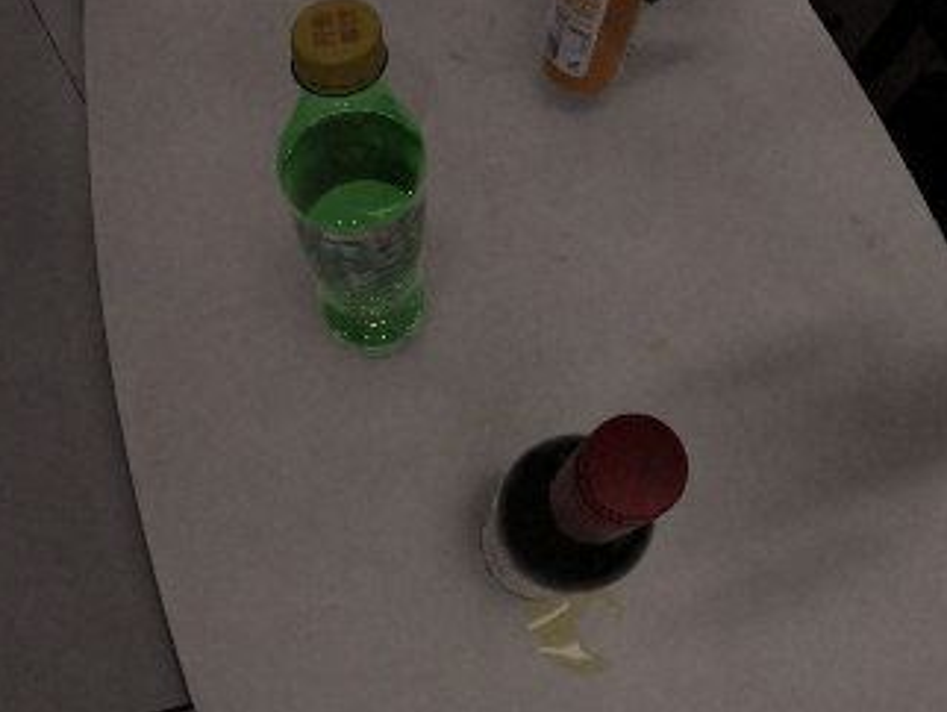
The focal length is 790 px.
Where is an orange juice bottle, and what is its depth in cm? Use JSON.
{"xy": [592, 45], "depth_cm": 44.1}
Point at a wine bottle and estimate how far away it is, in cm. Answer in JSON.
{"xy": [516, 551], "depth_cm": 27.9}
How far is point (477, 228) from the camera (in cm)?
48.5
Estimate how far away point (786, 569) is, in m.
0.45
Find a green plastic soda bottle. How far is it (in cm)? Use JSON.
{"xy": [380, 210], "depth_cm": 29.3}
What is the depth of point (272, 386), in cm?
43.1
